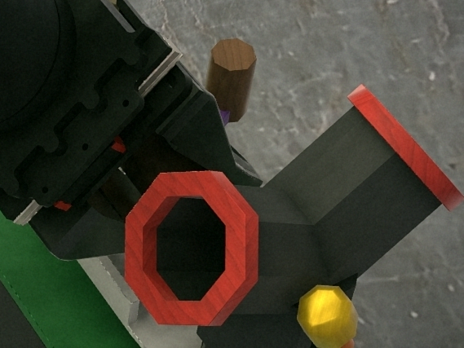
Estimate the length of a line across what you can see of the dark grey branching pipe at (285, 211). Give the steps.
Actual size ≈ 10.0 cm
Edge pixels: (167, 325), (389, 112)
Size in the image = √((389 - 167)² + (325 - 112)²) = 308 px
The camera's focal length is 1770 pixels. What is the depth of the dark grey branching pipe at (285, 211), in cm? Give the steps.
Distance from the camera = focal length × actual size / size in the image = 1770 × 10.0 / 308 = 57.5 cm
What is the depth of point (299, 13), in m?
1.01
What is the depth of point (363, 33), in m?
1.00
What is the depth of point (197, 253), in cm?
58.8
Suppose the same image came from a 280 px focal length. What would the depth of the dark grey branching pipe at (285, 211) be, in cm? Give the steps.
Distance from the camera = focal length × actual size / size in the image = 280 × 10.0 / 308 = 9.1 cm
